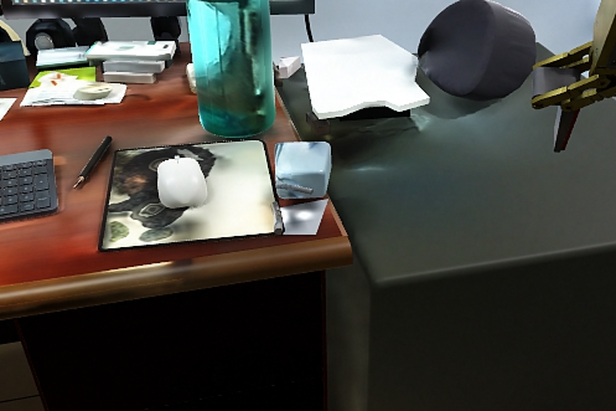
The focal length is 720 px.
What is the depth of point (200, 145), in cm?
101.2
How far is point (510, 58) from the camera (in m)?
1.281
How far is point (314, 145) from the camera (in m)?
0.933
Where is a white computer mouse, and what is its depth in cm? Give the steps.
Location: (180, 173)
Opposite edges: (157, 185), (204, 178)
Size in the image = sqrt((204 - 157)^2 + (185 - 178)^2) = 48 px
Actual size ≈ 5.6 cm
Distance = focal length * actual size / size in the image = 720 * 5.6 / 48 = 84.0 cm
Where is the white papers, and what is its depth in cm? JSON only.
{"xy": [373, 70], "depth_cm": 124.0}
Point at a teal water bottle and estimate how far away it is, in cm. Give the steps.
Location: (247, 93)
Opposite edges: (193, 70), (272, 65)
Size in the image = sqrt((272 - 193)^2 + (70 - 65)^2) = 79 px
Actual size ≈ 10.9 cm
Distance = focal length * actual size / size in the image = 720 * 10.9 / 79 = 99.3 cm
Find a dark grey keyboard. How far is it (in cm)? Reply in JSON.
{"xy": [27, 184], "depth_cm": 90.3}
